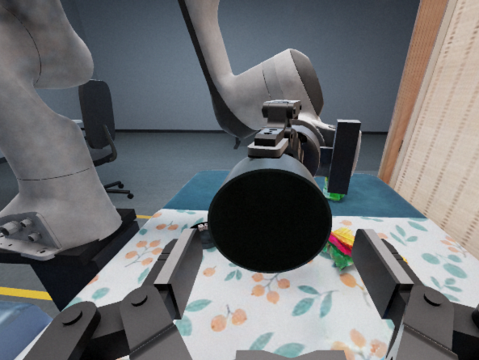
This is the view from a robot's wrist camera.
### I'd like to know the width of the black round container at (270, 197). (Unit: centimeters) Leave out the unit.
8

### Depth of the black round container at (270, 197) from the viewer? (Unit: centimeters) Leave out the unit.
20

